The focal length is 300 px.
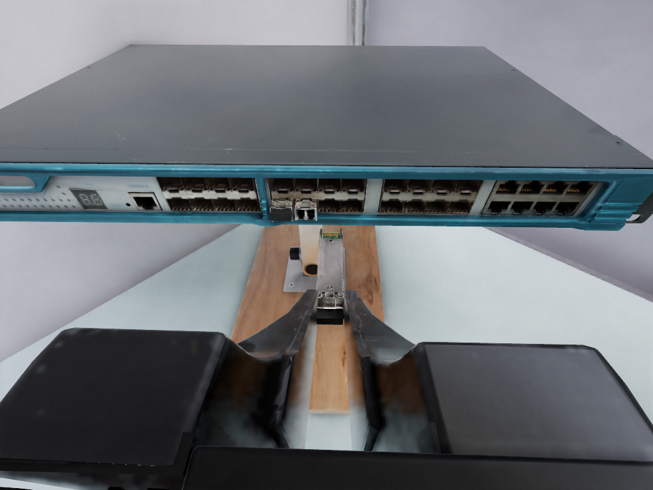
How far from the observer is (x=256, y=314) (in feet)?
1.47

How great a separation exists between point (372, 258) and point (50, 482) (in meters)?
0.50

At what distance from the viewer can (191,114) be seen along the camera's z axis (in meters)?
0.22

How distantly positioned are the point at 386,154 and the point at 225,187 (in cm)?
10.0

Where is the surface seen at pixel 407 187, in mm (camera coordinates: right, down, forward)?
(49, -34, 177)

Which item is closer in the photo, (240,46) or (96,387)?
(96,387)

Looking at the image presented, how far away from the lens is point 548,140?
191 millimetres

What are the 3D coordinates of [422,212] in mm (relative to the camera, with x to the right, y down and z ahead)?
(62, -21, 191)

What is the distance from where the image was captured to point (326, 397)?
0.36 meters

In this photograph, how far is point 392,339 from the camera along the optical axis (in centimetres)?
8.2

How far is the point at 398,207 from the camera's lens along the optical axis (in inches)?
7.66

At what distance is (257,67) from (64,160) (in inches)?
7.95

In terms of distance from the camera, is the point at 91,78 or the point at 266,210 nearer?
the point at 266,210

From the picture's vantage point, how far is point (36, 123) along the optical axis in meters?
0.21

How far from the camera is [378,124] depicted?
207 millimetres

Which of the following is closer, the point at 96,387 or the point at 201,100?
the point at 96,387

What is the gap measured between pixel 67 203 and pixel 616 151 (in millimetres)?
346
